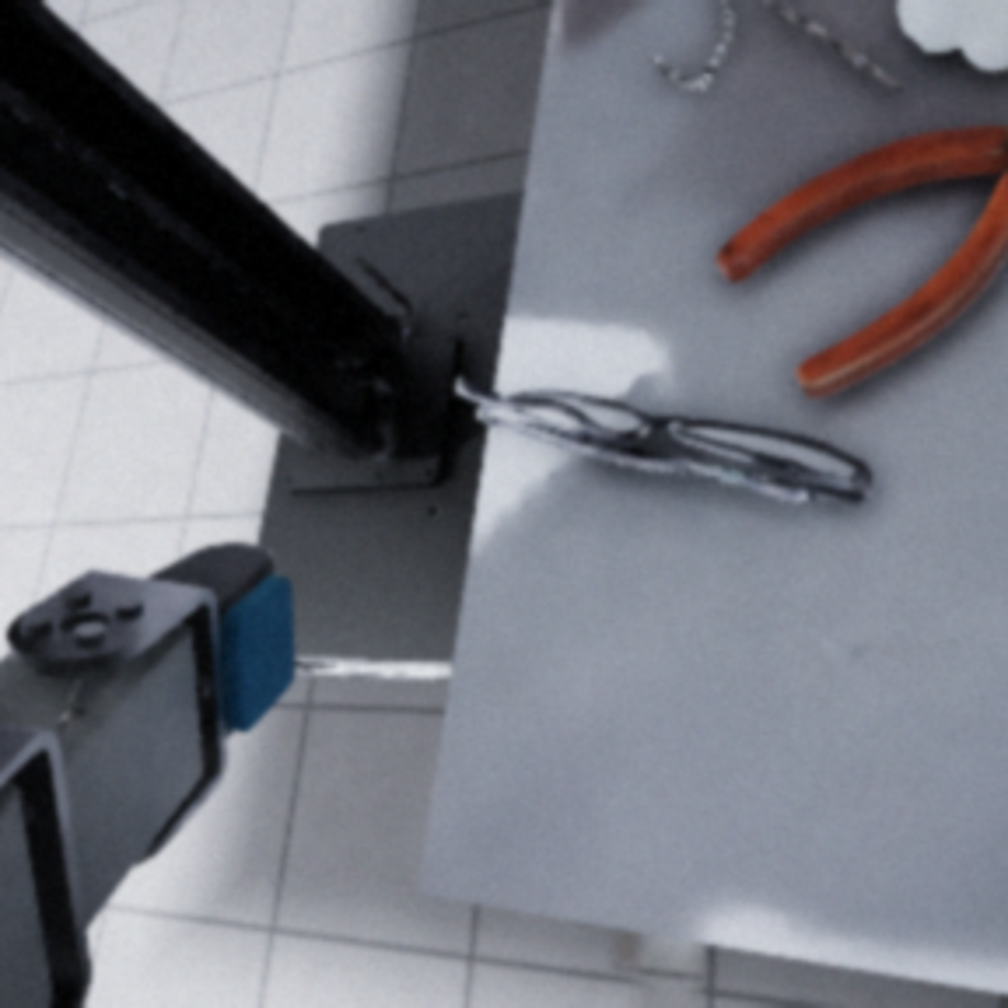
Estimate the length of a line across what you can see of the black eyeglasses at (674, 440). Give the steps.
Real size ≈ 13.0 cm
Opposite edges: (458, 394), (870, 483)
Size in pixels = sqrt((870 - 458)^2 + (483 - 394)^2) = 422 px
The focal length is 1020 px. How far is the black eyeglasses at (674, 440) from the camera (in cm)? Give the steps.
Depth = focal length * real size / size in pixels = 1020 * 13.0 / 422 = 31.4 cm
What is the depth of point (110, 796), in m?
0.130
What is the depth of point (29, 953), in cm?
11.5
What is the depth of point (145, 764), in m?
0.139
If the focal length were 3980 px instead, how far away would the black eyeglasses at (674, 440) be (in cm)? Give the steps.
Depth = focal length * real size / size in pixels = 3980 * 13.0 / 422 = 122.6 cm
